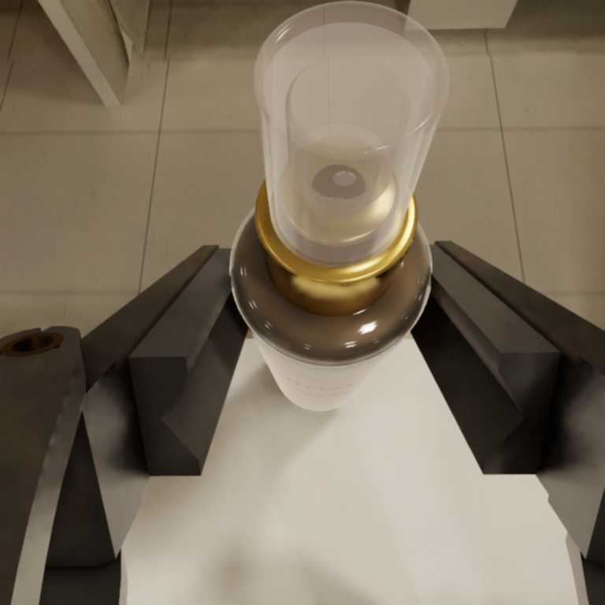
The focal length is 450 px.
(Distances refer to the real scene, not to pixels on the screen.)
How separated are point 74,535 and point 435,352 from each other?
0.068 metres

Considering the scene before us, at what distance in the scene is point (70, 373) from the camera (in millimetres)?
42

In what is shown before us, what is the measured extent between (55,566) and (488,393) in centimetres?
6.3

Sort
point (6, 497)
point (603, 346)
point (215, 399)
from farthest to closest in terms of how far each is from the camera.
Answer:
point (215, 399) > point (603, 346) > point (6, 497)

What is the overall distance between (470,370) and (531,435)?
17mm

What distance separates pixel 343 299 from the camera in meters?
0.074

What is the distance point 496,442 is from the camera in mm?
62

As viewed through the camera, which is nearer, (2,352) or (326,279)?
(2,352)

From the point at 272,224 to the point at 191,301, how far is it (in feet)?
0.066

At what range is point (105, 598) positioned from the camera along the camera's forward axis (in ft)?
0.162

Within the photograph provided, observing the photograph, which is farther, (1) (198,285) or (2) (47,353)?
(1) (198,285)

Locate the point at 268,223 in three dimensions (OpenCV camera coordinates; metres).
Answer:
(-0.005, -0.012, 0.071)

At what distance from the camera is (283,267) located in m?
0.069

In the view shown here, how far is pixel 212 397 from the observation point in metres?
0.077

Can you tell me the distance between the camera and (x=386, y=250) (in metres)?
0.069

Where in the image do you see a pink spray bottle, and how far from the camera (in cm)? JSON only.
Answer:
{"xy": [360, 309], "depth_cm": 8.2}

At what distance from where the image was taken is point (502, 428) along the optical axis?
0.063 metres

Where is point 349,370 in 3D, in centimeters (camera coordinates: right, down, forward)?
(1.0, 1.5, 9.6)
